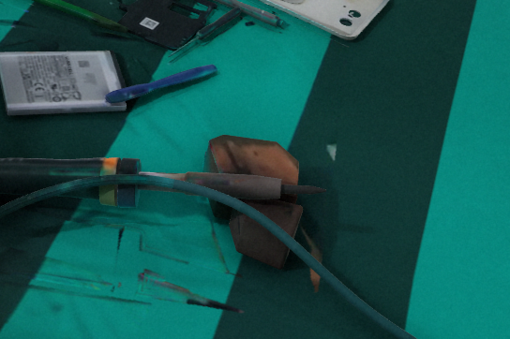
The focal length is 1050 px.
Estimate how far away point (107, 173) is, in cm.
51.8
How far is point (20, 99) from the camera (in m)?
0.585
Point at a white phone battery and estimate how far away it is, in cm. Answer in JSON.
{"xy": [23, 88], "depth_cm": 59.3}
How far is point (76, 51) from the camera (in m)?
0.629
